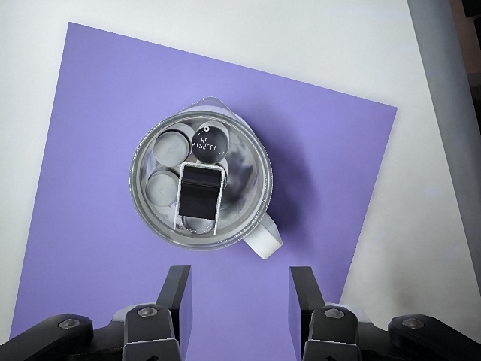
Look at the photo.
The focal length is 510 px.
- L/R offset to the spot at pixel x=361, y=250 from the tips (centimetres)? Just the number. Positive means right.
= +10.1
- Figure out whether the spot at pixel x=150, y=68 lies left or right of the hand.
= left
- How far must I translate sideways so my jaws align with the spot at pixel x=10, y=285 (centimetres)? Just the number. Positive means right.
= -19.0
- how far ahead along the gripper direction is the spot at pixel x=150, y=68
(Unit: centimetres) Just the number.
= 23.0
- How much higher or lower than the tool line is the spot at pixel x=150, y=68, as seen by the wrist camera (centimetres)? Just the number. Use signs: + is down.
= -8.5
